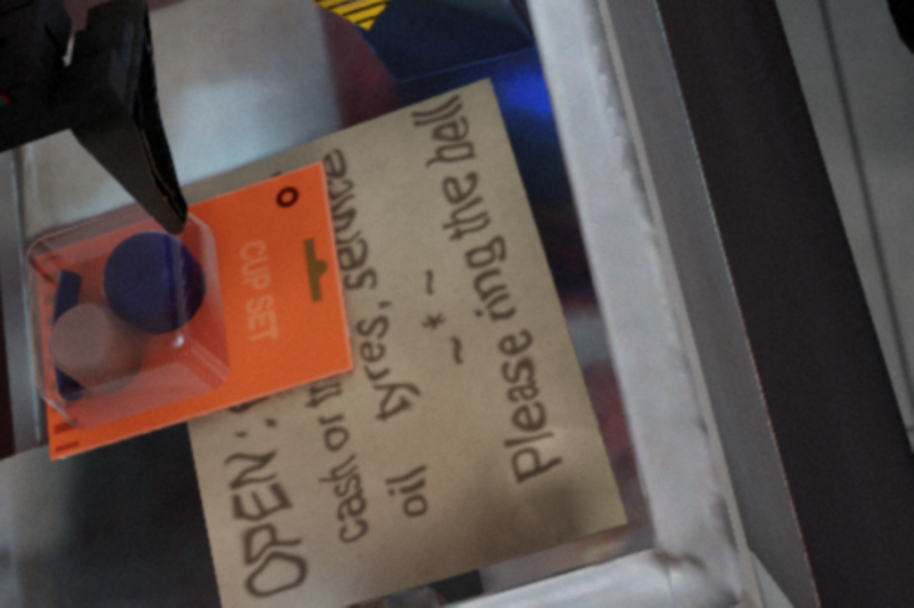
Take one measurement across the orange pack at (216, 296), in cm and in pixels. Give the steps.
Actual size ≈ 11.3 cm
Edges: (32, 352), (338, 260)
Size in the image = √((338 - 32)² + (352 - 260)²) = 320 px
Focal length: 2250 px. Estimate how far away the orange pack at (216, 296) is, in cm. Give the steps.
Depth = focal length · actual size / size in the image = 2250 · 11.3 / 320 = 79.5 cm
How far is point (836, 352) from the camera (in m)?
1.39
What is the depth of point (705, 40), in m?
1.22
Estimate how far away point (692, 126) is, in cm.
102.2
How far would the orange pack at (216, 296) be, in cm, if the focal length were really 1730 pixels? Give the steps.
Depth = focal length · actual size / size in the image = 1730 · 11.3 / 320 = 61.1 cm
